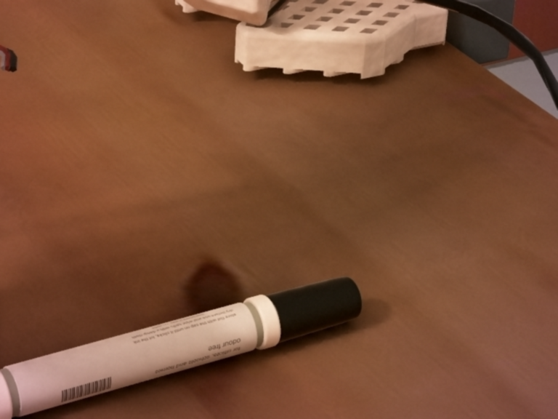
In camera coordinates, the spot at (554,382) has a depth of 62.0 cm.
The distance between the lens and the white marker at (19,389) is 58.3 cm.
Between the spot at (280,39) and the spot at (197,299), the one that lies farther from the camera is the spot at (280,39).
The distance from the camera to the spot at (16,157) is 72.3 cm.
The spot at (552,9) is at a depth of 237.3 cm.
